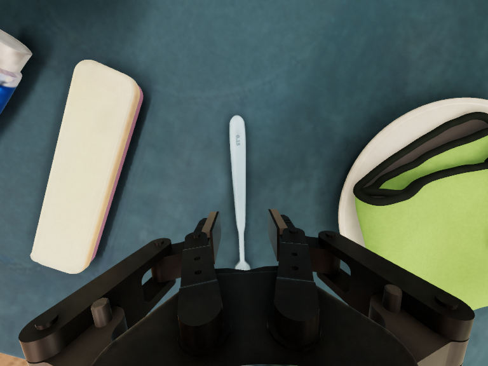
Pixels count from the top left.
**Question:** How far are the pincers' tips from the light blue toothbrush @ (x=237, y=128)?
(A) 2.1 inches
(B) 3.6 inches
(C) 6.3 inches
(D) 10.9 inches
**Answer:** (B)

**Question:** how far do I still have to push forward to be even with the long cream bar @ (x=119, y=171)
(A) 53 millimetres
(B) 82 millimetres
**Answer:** (A)

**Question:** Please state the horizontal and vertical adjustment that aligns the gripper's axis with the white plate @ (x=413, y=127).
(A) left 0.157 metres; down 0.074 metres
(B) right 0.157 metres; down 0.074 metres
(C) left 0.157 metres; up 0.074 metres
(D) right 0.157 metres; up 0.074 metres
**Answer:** (D)

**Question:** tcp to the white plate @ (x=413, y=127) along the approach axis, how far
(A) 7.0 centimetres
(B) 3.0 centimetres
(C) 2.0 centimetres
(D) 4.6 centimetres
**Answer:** (D)

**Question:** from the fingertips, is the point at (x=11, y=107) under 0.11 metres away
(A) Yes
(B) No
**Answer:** (B)

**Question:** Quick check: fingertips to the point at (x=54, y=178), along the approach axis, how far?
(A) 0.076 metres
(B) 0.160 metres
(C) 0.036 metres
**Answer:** (C)

